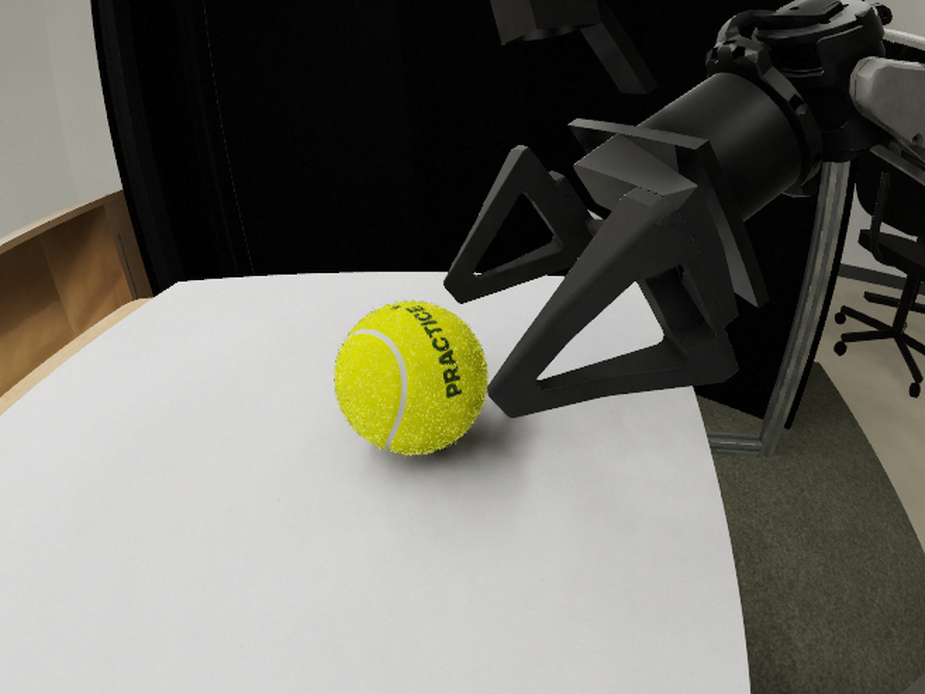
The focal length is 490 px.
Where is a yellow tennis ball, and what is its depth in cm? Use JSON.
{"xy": [421, 370], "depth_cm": 17.9}
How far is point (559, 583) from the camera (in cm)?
15.7
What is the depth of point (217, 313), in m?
0.39
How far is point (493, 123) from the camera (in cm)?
117.8
